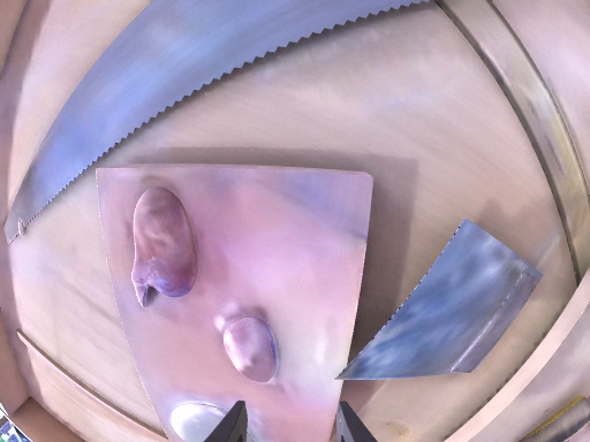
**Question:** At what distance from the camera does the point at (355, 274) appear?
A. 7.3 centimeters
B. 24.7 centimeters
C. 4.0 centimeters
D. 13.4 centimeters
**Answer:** D

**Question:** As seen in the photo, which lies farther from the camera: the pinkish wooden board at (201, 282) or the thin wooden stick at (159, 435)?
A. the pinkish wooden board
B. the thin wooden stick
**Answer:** B

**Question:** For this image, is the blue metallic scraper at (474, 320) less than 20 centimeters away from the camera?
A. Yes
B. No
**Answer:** A

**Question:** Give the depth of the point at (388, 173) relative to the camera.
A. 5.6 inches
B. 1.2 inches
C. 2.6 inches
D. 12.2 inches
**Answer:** A

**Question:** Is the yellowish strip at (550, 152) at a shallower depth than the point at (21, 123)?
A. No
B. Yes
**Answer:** B

